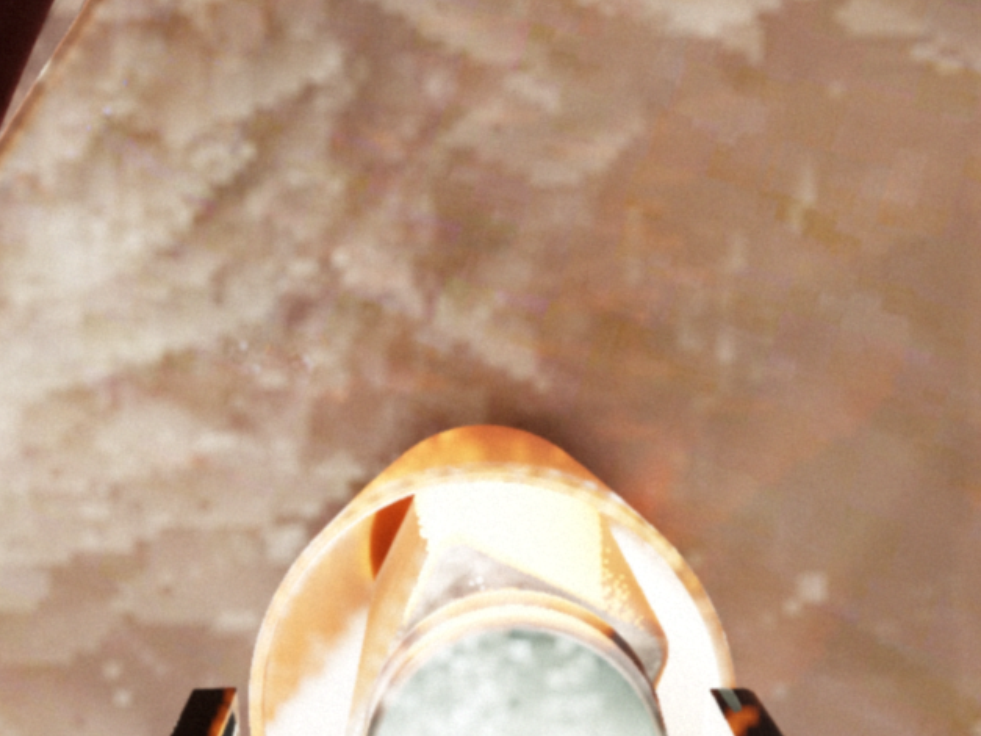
Q: how far in front of the tool tip is the point at <229, 290>, along the approach
Use cm. Just the number.
A: 9.8
Q: On which side, left or right, of the fingers is the point at <229, 290>?
A: left
Q: The point at <229, 290>: how far above or below the gripper axis, as the wrist camera sees it in cm? Just the number. Positive means down.
A: -5.5
Q: What's the distance from the claw tips to the point at <515, 205> in cm? Just the number.
A: 12.3
